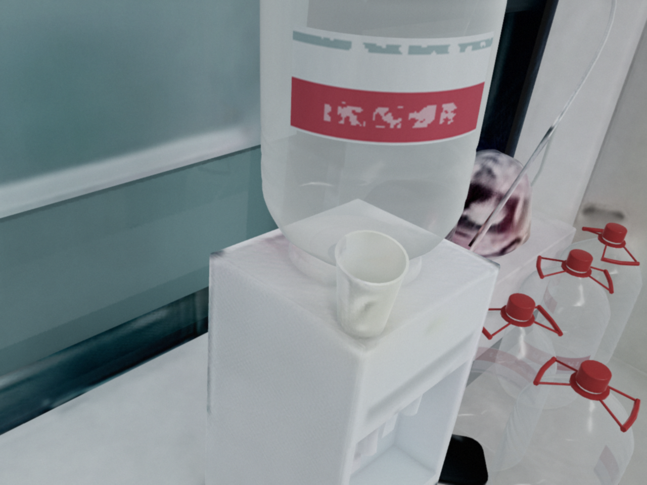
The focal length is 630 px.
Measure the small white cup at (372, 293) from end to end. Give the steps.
Real size ≈ 12.1 cm
Edge pixels: (370, 230), (375, 336)
Apparent size = √((375 - 370)² + (336 - 230)²) = 106 px
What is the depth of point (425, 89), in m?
0.605
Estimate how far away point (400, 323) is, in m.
0.742
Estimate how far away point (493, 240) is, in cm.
177.2
